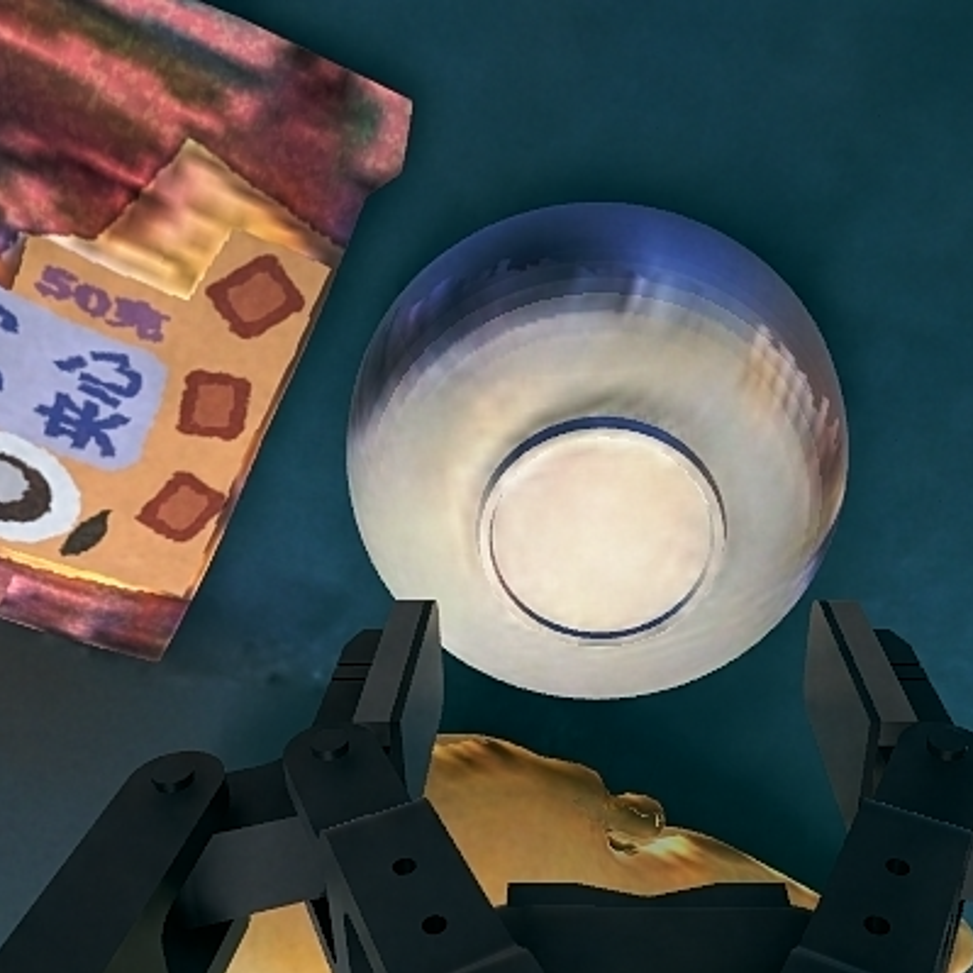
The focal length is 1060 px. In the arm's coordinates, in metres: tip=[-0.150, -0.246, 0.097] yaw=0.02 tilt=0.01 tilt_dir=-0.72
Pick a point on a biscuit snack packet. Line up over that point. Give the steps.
Biscuit snack packet: at (45, 213)
Spot straight below the gripper: (614, 533)
Error right in the image ≈ -0.118 m
Error up in the image ≈ 0.060 m
Image right, in the arm's axes = (cos(yaw), sin(yaw)) = (cos(0.02), sin(0.02)) = (1.000, 0.020)
Image up, in the arm's axes = (-sin(yaw), cos(yaw)) = (-0.020, 1.000)
Move = error right · image right + error up · image up = -0.118 · (1.000, 0.020) + 0.060 · (-0.020, 1.000) = (-0.119, 0.058) m
Target = tip + move = (-0.150, -0.246) + (-0.119, 0.058) = (-0.269, -0.188) m
Length of the move = √((-0.119)² + 0.058²) = 0.132 m
Lined up before the move (within 0.02 m)? 0.132 ≥ 0.02, so no
